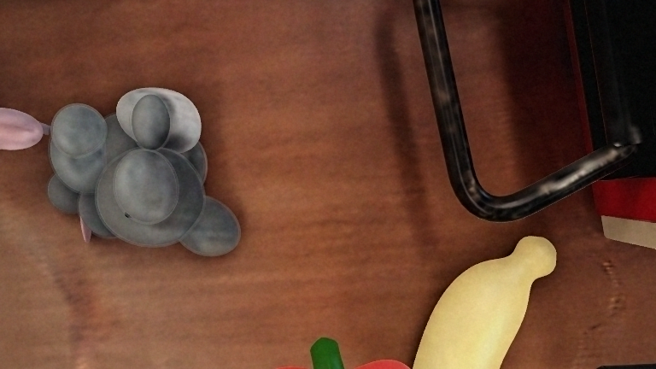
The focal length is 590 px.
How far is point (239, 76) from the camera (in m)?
0.218
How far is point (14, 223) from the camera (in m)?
0.216
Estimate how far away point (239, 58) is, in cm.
21.8
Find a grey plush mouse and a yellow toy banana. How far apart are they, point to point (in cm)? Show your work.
Grey plush mouse: pixel (112, 155), depth ≈ 19.1 cm
Yellow toy banana: pixel (471, 313), depth ≈ 19.7 cm
Difference across the image ≈ 12.8 cm
Depth difference = 19.7 − 19.1 = 0.6 cm
Total distance = √(difference across the image² + depth difference²) = √(12.8² + 0.6²) = 12.8 cm
